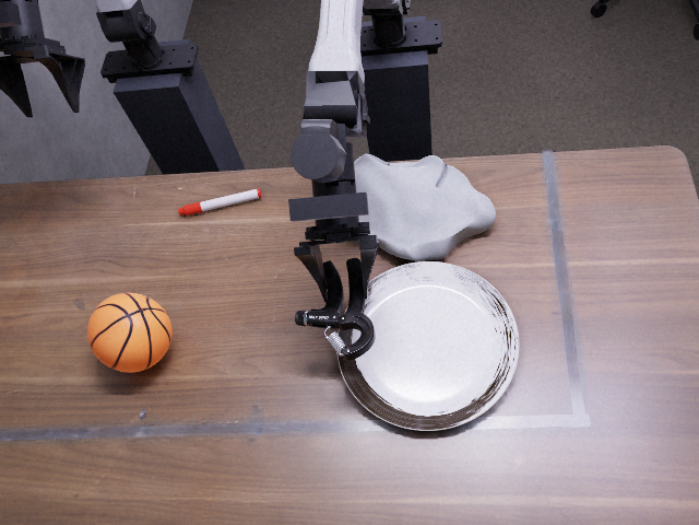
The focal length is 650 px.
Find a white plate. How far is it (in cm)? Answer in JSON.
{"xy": [419, 346], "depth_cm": 93.6}
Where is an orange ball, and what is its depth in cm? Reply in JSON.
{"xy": [121, 330], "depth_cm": 89.6}
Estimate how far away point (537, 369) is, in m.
0.898
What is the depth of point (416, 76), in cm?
126.2
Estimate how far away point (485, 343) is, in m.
0.925
